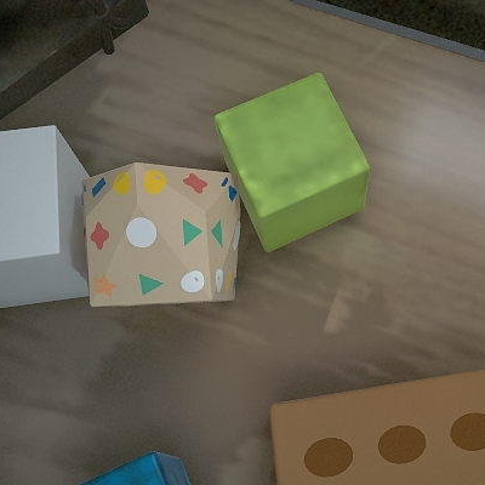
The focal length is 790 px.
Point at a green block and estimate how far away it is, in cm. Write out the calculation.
Pixel: (285, 181)
Opposite edges: (265, 93), (325, 226)
Size in the image = √((325 - 265)² + (226 - 93)²) = 146 px
True size ≈ 7.1 cm
Depth = focal length · true size / size in the image = 790 · 7.1 / 146 = 38.4 cm
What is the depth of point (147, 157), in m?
0.412
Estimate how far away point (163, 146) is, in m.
0.415
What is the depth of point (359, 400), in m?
0.330
